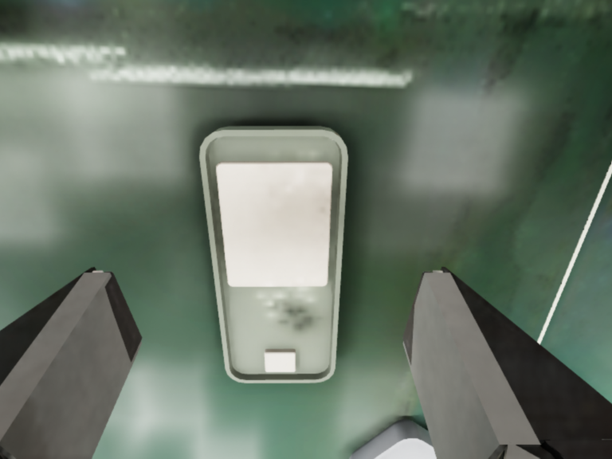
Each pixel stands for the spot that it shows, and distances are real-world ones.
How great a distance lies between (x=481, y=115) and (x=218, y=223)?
0.338 ft

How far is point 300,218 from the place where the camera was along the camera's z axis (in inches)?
4.81

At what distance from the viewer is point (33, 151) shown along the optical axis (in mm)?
122

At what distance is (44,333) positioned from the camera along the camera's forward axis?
63 millimetres

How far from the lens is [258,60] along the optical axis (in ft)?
0.366

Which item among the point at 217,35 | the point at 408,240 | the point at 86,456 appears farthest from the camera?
the point at 408,240

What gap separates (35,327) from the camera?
0.213 ft

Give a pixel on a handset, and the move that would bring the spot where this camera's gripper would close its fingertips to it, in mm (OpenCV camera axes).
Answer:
[292,334], offset (3, 31, 55)

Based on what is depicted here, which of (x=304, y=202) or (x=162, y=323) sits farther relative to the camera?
(x=162, y=323)

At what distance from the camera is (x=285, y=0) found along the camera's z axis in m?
0.105

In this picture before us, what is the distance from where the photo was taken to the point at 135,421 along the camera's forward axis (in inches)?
7.19

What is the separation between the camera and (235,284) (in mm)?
133

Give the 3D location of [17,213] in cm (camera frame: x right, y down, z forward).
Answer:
(-11.5, -0.6, 13.1)

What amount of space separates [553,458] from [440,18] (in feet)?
0.383

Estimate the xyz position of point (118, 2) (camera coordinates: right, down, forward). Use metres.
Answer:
(-0.059, -0.071, 0.104)

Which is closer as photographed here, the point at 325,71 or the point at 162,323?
the point at 325,71

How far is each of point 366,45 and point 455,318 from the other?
90mm

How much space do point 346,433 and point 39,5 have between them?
231 millimetres
